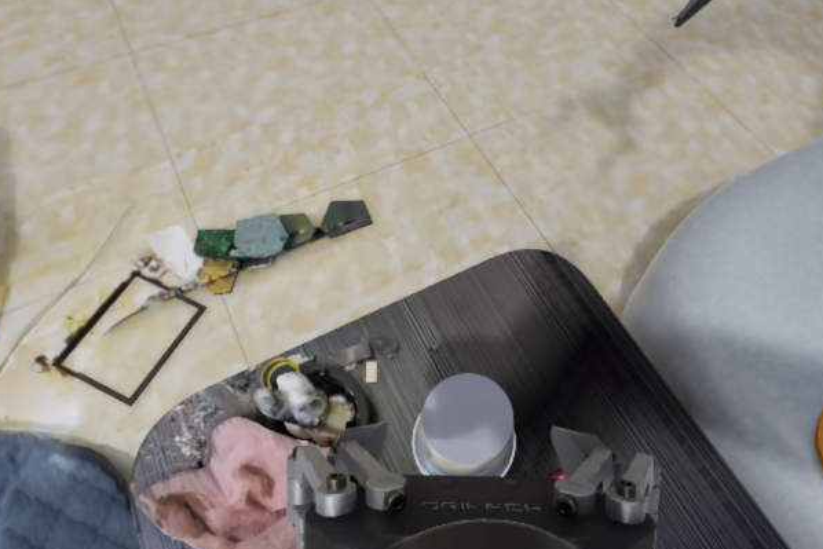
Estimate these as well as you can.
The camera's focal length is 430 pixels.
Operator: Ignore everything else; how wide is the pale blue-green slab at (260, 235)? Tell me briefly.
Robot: About 3.2 inches.
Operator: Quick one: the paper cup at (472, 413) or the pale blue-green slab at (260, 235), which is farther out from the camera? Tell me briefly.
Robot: The pale blue-green slab is farther.
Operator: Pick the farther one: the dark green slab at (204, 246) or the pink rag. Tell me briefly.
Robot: The dark green slab is the more distant one.
